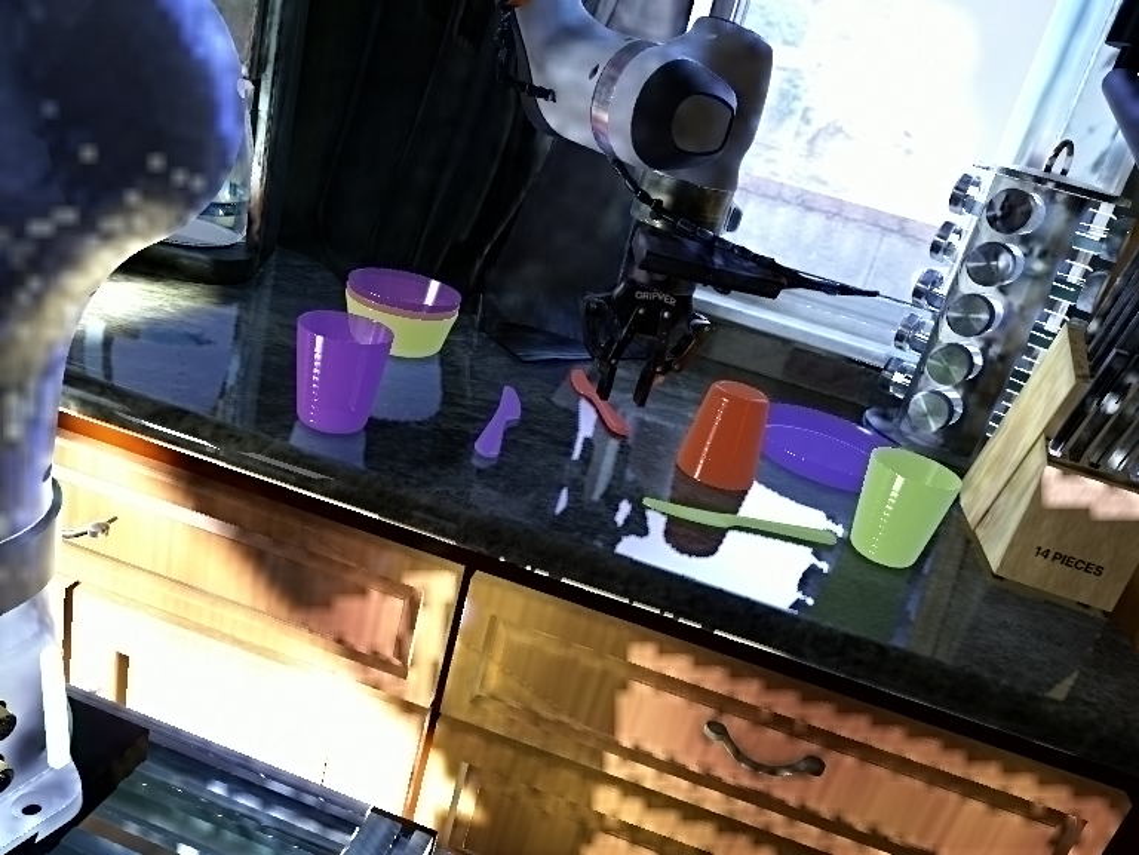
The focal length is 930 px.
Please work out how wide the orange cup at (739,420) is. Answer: Best guess: 0.068 m.
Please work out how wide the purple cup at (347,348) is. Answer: Best guess: 0.067 m.
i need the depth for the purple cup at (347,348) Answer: 0.717 m, roughly.
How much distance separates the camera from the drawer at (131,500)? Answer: The camera is 0.789 m from the drawer at (131,500).
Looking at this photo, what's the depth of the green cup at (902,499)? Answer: Estimated at 0.756 m.
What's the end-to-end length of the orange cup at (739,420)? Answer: I make the orange cup at (739,420) about 0.100 m.
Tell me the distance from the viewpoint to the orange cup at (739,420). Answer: The orange cup at (739,420) sits about 0.840 m away.
